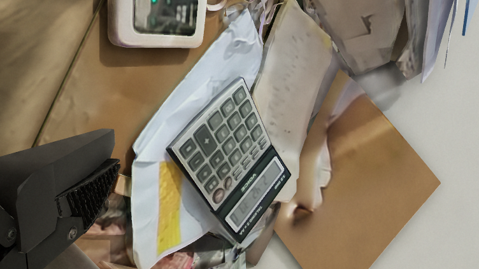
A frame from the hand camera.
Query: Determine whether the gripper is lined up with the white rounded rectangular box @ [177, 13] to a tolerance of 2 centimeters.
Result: nope
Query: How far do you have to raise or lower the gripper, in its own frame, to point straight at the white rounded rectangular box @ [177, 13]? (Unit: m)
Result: 0.046 meters up
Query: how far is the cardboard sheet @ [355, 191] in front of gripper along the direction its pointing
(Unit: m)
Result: roughly 0.312 meters
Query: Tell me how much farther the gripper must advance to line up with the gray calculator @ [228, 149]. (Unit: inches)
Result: roughly 7.3 inches
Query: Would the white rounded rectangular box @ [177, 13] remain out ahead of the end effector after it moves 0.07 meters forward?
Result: yep
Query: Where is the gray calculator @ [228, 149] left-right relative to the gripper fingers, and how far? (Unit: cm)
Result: 4.1 centimeters right
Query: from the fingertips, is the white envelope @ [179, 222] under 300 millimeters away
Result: yep
